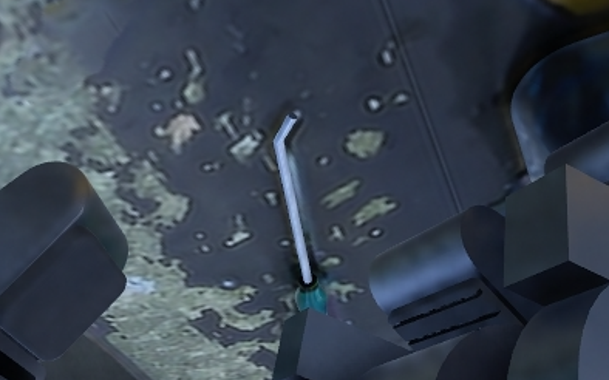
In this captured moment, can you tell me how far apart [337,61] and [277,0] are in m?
0.026

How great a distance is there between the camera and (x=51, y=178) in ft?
0.340

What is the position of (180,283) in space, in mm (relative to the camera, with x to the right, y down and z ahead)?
(-49, 36, 275)

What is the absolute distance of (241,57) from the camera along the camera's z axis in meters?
0.197

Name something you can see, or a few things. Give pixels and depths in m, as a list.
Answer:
- green handled pick [309,298]: 0.267 m

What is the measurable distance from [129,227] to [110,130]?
47 mm

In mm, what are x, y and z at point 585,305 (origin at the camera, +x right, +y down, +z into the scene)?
(10, 4, 28)

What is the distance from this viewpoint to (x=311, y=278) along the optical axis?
0.264 m

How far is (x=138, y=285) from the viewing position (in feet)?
0.903

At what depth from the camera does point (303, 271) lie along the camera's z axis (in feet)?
0.852

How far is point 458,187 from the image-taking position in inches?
9.48

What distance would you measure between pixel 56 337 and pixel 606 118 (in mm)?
133

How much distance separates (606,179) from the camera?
10.8cm

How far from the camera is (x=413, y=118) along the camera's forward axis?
217 millimetres
